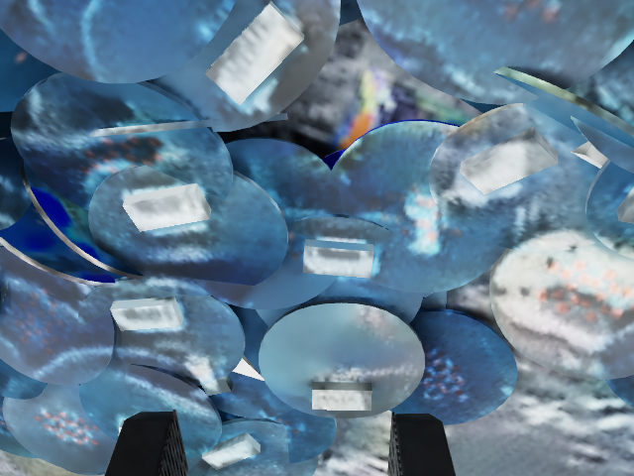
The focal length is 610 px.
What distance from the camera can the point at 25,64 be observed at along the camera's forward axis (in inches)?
3.51

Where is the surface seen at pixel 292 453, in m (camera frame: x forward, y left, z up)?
(0.151, 0.006, -0.053)

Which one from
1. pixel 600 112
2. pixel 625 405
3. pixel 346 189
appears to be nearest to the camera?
pixel 600 112

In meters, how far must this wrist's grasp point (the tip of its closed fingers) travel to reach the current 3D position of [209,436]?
0.036

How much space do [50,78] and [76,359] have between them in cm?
6.8

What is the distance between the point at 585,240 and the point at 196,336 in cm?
7.6

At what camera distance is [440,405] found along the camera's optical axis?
138 millimetres

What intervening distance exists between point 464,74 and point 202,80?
0.035 meters

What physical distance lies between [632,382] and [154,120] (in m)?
0.102

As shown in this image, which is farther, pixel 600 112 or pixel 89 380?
pixel 89 380

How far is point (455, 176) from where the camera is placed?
9.7 centimetres

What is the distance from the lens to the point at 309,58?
0.082 metres

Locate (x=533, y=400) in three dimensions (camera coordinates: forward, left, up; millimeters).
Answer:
(135, -47, -36)

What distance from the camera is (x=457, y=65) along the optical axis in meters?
0.075

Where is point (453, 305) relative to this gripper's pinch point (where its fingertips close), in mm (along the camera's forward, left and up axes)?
(15, -34, 22)

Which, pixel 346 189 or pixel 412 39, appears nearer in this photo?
pixel 412 39

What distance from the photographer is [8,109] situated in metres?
0.093

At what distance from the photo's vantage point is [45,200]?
106 millimetres

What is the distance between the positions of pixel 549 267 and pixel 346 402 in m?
0.050

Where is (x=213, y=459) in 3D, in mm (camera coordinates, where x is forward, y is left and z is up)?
(147, 25, -53)

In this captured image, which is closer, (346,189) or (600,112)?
(600,112)

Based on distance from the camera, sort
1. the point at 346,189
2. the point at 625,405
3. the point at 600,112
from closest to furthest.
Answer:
the point at 600,112 < the point at 346,189 < the point at 625,405

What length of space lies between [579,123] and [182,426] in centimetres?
10.8

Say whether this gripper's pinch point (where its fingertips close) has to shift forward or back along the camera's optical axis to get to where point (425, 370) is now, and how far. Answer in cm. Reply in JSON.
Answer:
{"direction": "forward", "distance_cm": 2.0}

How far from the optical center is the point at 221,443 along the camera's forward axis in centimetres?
14.6

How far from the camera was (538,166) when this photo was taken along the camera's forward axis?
0.088 metres

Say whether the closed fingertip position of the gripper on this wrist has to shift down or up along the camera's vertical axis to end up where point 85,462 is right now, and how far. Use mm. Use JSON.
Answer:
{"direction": "down", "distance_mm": 22}
